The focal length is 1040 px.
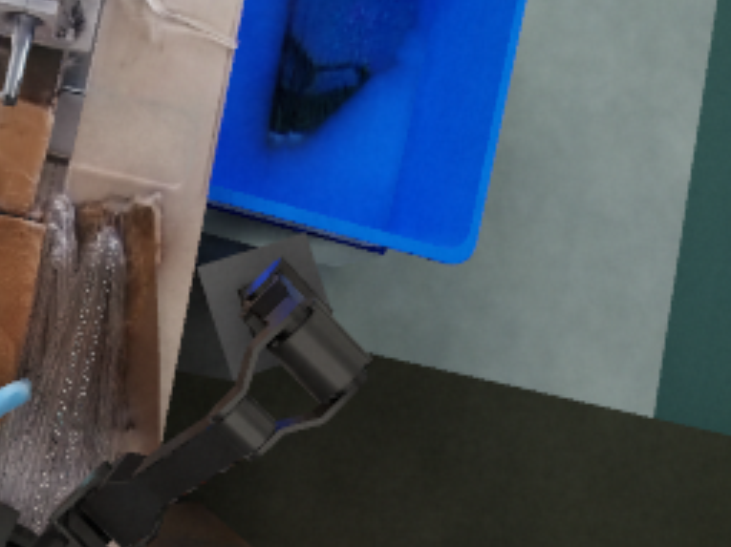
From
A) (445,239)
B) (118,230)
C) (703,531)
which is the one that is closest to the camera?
(118,230)

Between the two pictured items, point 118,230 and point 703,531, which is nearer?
point 118,230

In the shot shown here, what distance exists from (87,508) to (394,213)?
898mm

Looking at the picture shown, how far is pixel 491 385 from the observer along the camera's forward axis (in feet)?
6.78

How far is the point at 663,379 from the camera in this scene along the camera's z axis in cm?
218.6

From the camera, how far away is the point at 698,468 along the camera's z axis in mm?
2195

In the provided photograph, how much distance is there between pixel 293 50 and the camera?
1.69 metres

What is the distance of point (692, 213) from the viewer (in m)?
2.23

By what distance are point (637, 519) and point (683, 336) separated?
370 mm

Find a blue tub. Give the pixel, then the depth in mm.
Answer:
[388, 118], 1737 mm

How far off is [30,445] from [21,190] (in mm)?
281

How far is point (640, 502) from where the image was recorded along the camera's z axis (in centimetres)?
215.0

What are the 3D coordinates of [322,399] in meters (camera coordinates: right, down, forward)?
(-0.037, 0.101, 0.849)

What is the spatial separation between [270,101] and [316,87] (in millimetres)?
82

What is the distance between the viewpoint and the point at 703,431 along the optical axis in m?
2.21

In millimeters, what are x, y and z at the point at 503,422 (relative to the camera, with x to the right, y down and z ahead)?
(251, 281, 2068)

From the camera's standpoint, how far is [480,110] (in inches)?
60.03
